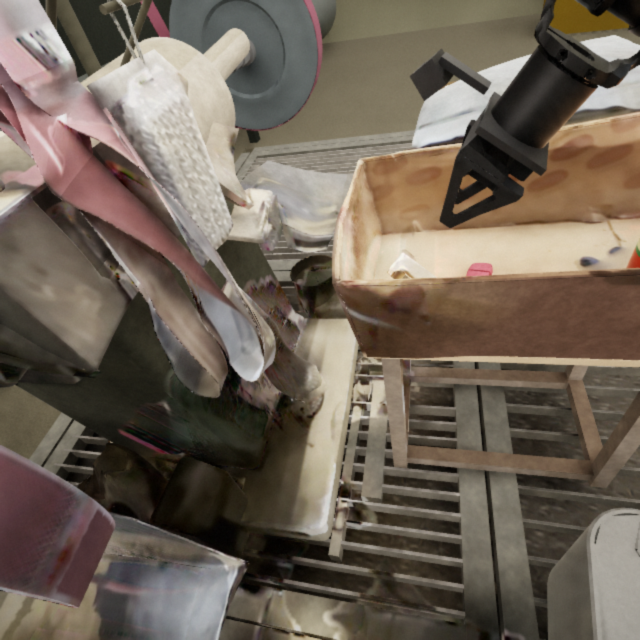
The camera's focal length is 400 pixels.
Checking the hanging belt at (198, 345) against the long twisted strip at (45, 105), the one with less depth is the long twisted strip.
Checking the white knitted sleeve at (153, 120) against the spot at pixel (398, 109), the one with less depth is the white knitted sleeve at (153, 120).
Checking the stand at (624, 442) against the spot at pixel (182, 573), the one with less depth is the spot at pixel (182, 573).
Checking the spot at pixel (599, 344) against the spot at pixel (124, 462), the one with less depth is the spot at pixel (599, 344).
Checking the spot at pixel (171, 416) against the spot at pixel (564, 69), the one with less depth is the spot at pixel (564, 69).
The spot at pixel (67, 152) sits 28.2 centimetres from the camera.
The distance from the hanging belt at (198, 345) to the spot at pixel (182, 573) is 27.5 centimetres.
